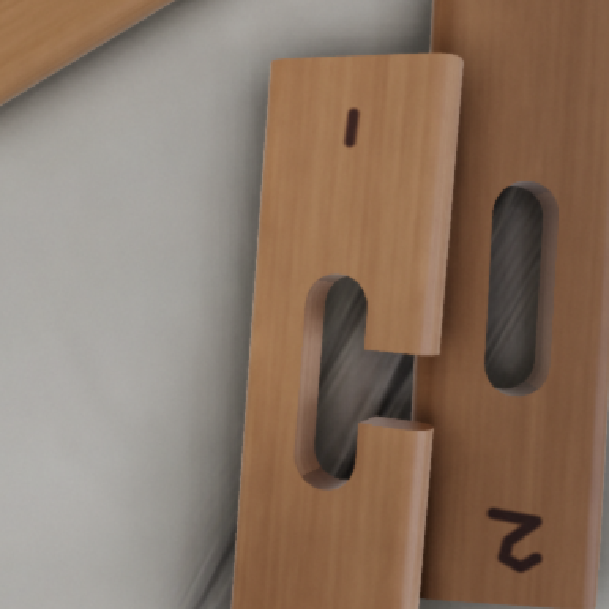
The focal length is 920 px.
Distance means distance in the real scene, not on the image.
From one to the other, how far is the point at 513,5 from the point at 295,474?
0.242 feet

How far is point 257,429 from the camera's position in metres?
0.14

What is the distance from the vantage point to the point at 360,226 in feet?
0.43

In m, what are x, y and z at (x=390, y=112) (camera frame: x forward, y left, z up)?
(0.129, -0.012, 0.026)

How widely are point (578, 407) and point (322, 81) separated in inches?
2.34

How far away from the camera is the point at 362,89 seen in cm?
13.1

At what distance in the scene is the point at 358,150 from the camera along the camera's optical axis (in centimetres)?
13.1

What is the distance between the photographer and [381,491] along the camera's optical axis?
0.13 m

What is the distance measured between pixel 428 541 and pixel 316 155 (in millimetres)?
59

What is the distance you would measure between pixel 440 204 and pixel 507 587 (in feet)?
0.19

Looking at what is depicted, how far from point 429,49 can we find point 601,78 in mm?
24

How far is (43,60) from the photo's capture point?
13.5 cm

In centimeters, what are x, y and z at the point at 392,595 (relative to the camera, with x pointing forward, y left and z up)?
(13.0, -1.2, -4.0)

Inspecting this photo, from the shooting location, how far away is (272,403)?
136mm

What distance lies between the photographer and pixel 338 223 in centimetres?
13.2

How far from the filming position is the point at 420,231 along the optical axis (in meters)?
0.13

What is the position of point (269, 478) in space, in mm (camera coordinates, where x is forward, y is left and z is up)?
(136, 5, -26)
